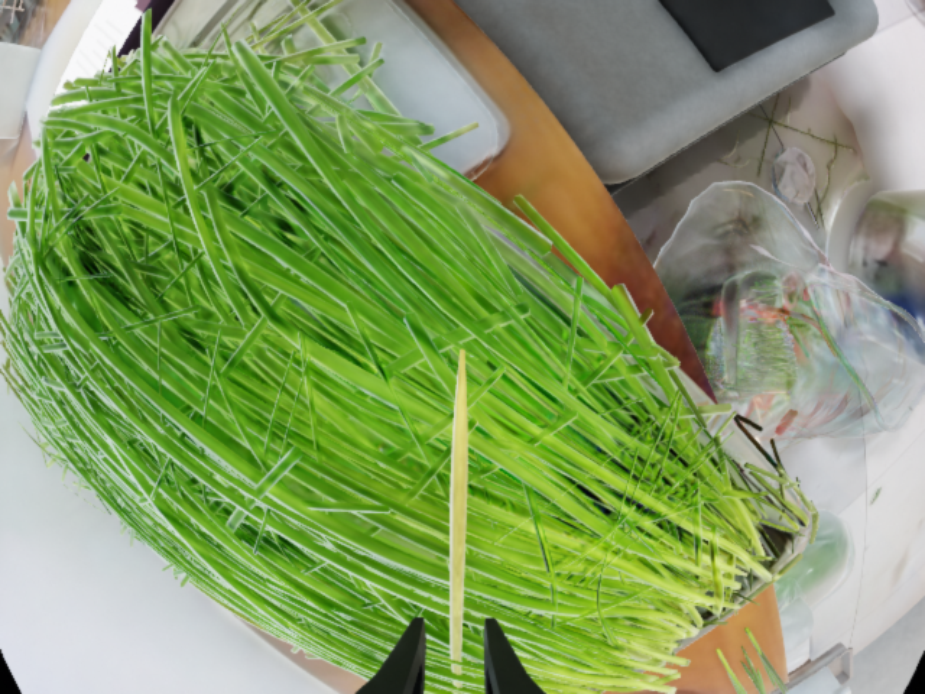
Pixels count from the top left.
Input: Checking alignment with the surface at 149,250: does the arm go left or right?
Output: My answer: left.
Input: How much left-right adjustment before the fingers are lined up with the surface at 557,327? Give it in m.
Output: Just about 0.032 m to the right.
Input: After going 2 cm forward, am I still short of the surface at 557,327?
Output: yes
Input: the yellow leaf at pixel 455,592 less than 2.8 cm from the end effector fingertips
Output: yes
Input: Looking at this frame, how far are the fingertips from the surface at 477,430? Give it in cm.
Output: 6.6 cm.
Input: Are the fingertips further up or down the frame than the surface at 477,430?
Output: In the frame, the fingertips appear further down.
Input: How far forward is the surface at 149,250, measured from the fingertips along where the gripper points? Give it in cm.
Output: About 3.3 cm, forward only.
